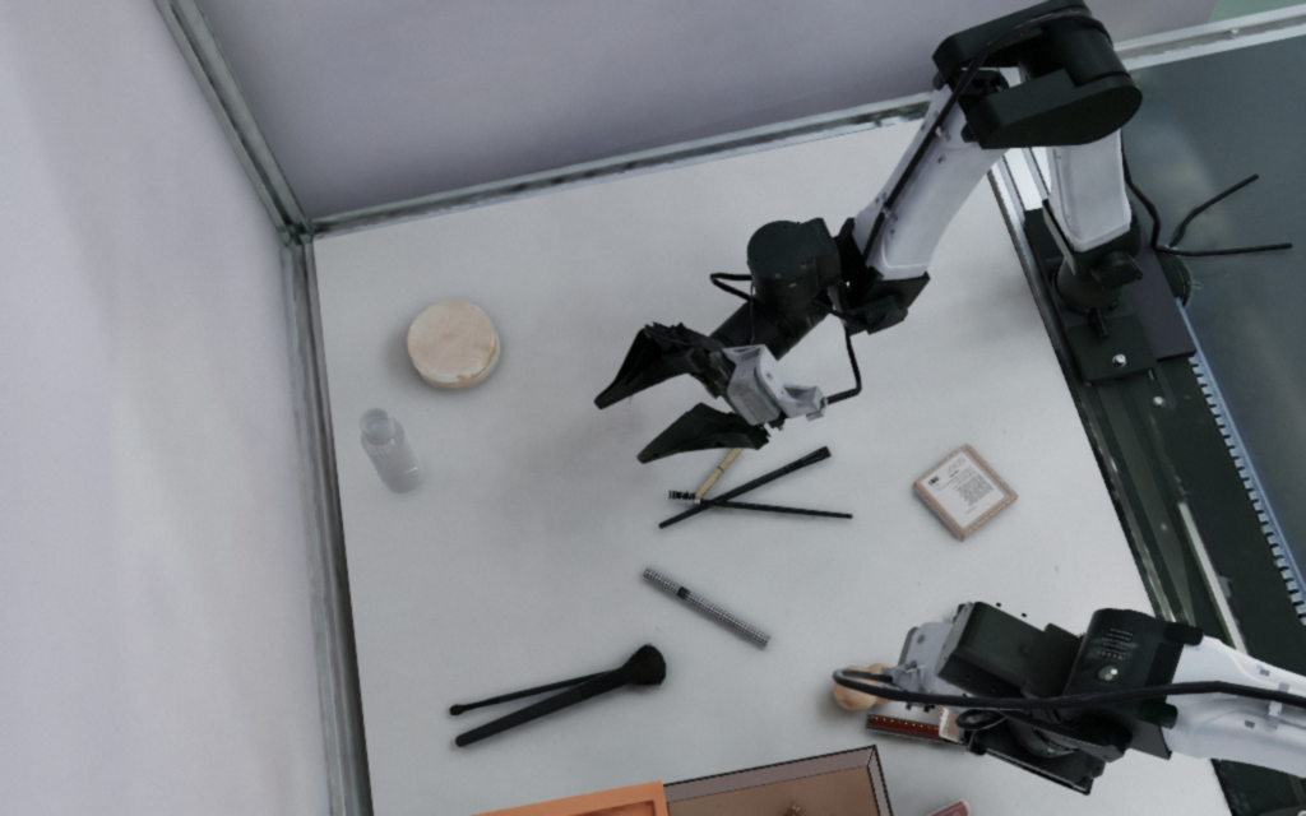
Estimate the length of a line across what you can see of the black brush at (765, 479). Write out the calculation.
Real size ~ 11.3 cm
Endpoints: (722, 500), (828, 450)
Size in pixels = sqrt((828 - 722)**2 + (500 - 450)**2) = 117 px
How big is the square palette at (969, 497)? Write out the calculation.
Real size ~ 7.1 cm
Endpoints: (938, 463), (990, 520)
Size in pixels = sqrt((990 - 938)**2 + (520 - 463)**2) = 77 px
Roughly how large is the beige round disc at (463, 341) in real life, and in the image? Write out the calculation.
Real size ~ 8.7 cm
Endpoints: (407, 341), (494, 341)
Size in pixels = 494 - 407 = 87 px
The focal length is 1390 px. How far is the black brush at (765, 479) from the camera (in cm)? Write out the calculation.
Distance from the camera = focal length * real size / size in pixels = 1390 * 11.3 / 117 = 134.2 cm
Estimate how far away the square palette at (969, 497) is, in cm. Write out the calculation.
Distance from the camera = focal length * real size / size in pixels = 1390 * 7.1 / 77 = 128.2 cm
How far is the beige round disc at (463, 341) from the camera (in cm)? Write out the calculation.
Distance from the camera = focal length * real size / size in pixels = 1390 * 8.7 / 87 = 139.0 cm
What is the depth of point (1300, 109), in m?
1.462
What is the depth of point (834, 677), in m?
0.899
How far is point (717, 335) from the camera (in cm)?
118.4
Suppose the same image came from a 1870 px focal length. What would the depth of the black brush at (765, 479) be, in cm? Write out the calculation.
Distance from the camera = focal length * real size / size in pixels = 1870 * 11.3 / 117 = 180.6 cm
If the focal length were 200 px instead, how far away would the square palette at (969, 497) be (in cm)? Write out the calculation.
Distance from the camera = focal length * real size / size in pixels = 200 * 7.1 / 77 = 18.4 cm
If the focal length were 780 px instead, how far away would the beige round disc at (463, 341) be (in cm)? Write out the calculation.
Distance from the camera = focal length * real size / size in pixels = 780 * 8.7 / 87 = 78.0 cm
